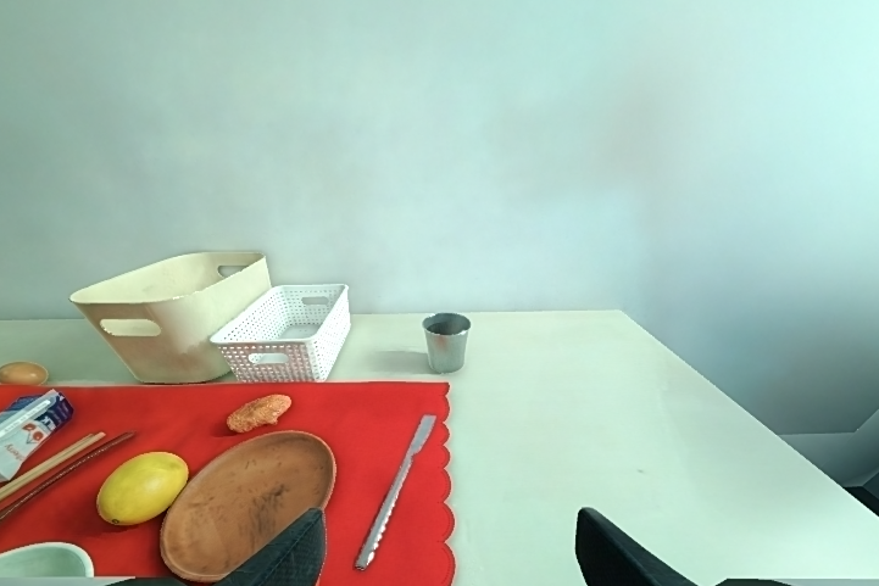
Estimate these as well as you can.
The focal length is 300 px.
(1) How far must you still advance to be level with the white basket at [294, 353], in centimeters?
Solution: 30.8 cm
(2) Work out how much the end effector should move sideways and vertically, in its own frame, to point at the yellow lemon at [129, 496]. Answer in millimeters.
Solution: left by 278 mm / down by 81 mm
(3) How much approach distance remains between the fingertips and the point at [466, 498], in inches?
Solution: 6.8 in
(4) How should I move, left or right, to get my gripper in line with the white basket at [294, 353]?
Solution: left
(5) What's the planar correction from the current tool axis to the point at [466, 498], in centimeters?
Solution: right by 2.0 cm / down by 11.5 cm
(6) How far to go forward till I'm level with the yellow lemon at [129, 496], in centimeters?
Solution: 13.1 cm
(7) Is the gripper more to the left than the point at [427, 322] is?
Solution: nope
